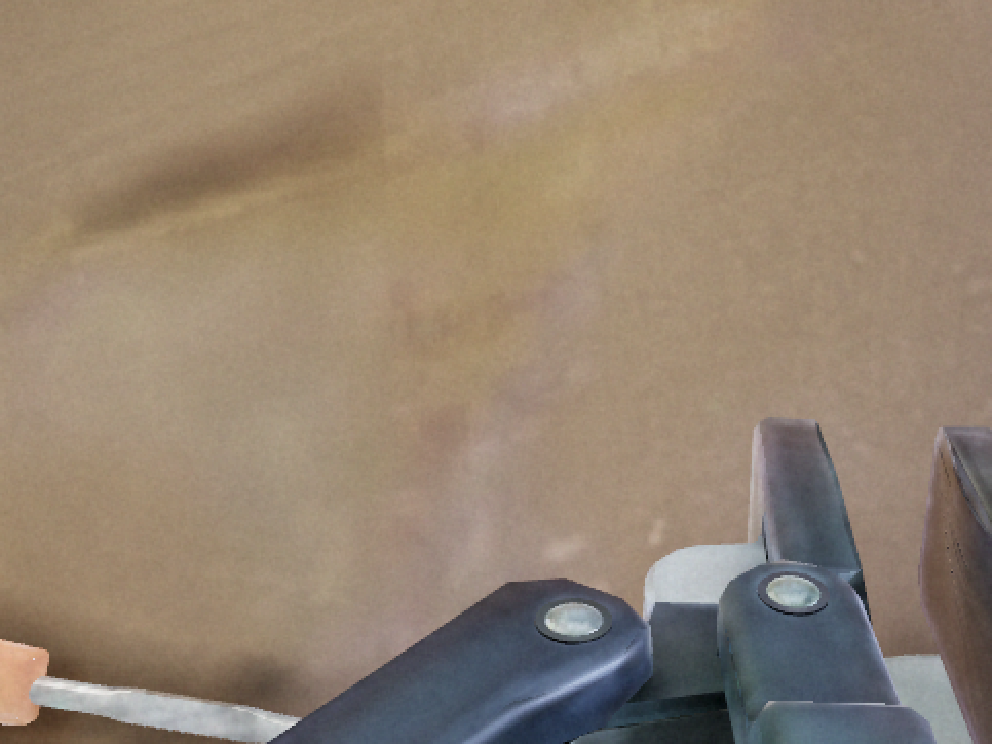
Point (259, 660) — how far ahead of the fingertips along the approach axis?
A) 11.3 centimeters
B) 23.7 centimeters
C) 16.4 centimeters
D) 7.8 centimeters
D) 7.8 centimeters
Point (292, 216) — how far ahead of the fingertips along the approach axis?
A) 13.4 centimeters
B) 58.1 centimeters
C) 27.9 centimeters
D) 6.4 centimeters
A) 13.4 centimeters
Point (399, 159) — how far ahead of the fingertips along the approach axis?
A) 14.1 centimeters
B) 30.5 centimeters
A) 14.1 centimeters
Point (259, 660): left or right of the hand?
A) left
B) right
A) left
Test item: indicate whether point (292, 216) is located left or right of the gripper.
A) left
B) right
A) left
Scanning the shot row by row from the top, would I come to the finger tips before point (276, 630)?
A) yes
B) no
A) yes
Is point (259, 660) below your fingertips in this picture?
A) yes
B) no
A) yes
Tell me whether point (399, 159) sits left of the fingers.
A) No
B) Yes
B) Yes
